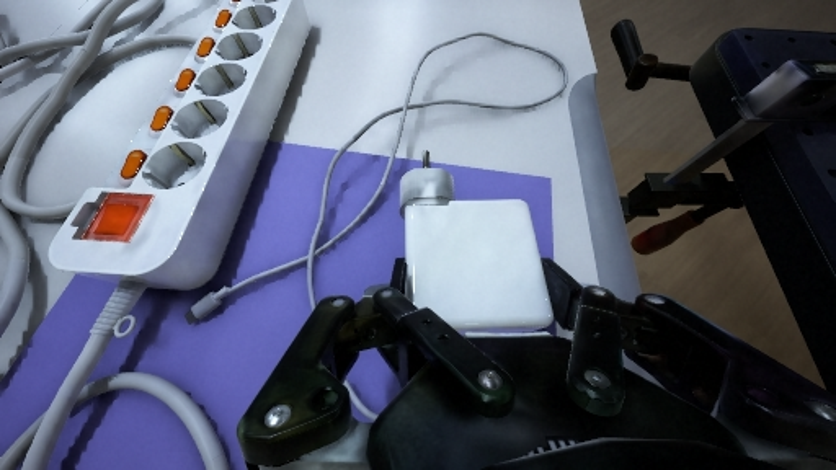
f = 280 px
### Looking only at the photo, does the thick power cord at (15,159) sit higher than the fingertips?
yes

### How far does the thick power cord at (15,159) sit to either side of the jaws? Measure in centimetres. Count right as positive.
-36.0

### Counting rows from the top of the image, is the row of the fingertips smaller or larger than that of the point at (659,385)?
smaller

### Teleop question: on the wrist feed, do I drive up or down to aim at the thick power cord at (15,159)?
up

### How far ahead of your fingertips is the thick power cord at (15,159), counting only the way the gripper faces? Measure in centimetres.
8.4

